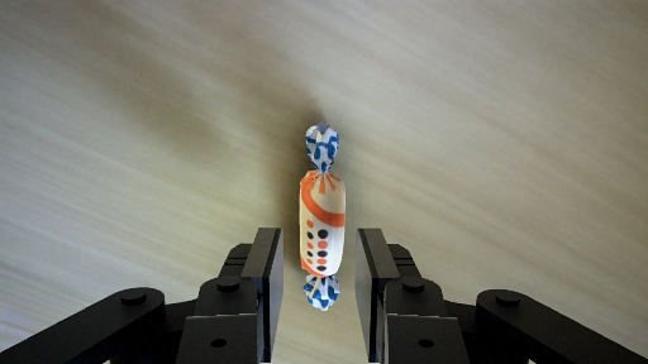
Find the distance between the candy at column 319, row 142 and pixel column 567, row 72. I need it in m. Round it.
Around 0.07 m.
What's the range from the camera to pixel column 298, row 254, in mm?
Around 192 mm.
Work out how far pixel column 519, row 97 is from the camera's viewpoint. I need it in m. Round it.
Around 0.16 m.
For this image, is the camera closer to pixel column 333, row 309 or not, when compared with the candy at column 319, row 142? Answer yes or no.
No.
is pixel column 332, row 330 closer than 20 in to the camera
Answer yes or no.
Yes.
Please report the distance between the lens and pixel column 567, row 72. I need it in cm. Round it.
Around 15 cm.
